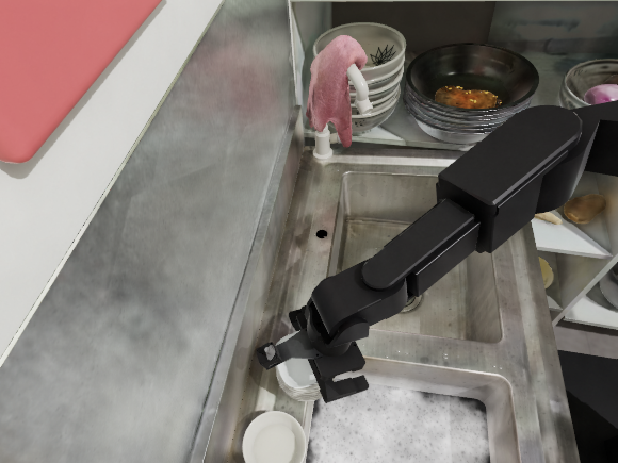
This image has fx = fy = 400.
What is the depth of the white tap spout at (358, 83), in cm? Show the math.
True span ≈ 8.7 cm
Opposite edges: (353, 63), (366, 115)
Apparent span = sqrt((366 - 353)^2 + (115 - 63)^2) = 54 px
Distance from the camera = focal length * true span / apparent span = 400 * 8.7 / 54 = 64.4 cm
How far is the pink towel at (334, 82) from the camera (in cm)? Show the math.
True span ≈ 15.1 cm
Opposite edges: (327, 122), (344, 35)
Apparent span = sqrt((344 - 327)^2 + (122 - 35)^2) = 89 px
Distance from the camera = focal length * true span / apparent span = 400 * 15.1 / 89 = 67.9 cm
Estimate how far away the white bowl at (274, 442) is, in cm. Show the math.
True span ≈ 9.3 cm
Opposite edges: (242, 445), (305, 445)
Apparent span = 305 - 242 = 63 px
Distance from the camera = focal length * true span / apparent span = 400 * 9.3 / 63 = 59.0 cm
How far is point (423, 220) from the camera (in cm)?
48.3
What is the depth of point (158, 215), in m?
0.369
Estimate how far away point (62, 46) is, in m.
0.213
